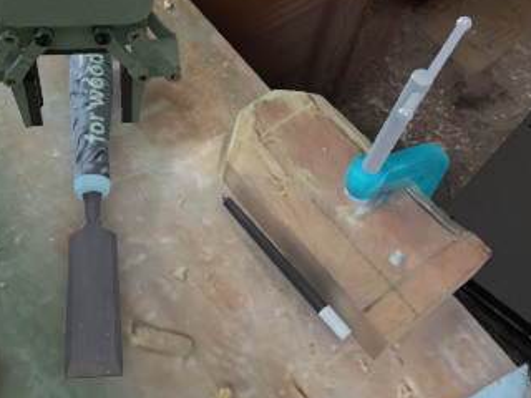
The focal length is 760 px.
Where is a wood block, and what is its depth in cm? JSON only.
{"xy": [302, 136], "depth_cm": 55.2}
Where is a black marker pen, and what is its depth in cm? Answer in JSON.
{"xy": [304, 284], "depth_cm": 51.6}
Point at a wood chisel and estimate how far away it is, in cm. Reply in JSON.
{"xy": [93, 244], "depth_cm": 52.2}
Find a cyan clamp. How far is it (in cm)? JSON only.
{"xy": [435, 163], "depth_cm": 53.1}
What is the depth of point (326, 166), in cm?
53.8
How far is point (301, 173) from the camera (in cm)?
53.4
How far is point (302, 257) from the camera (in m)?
0.515
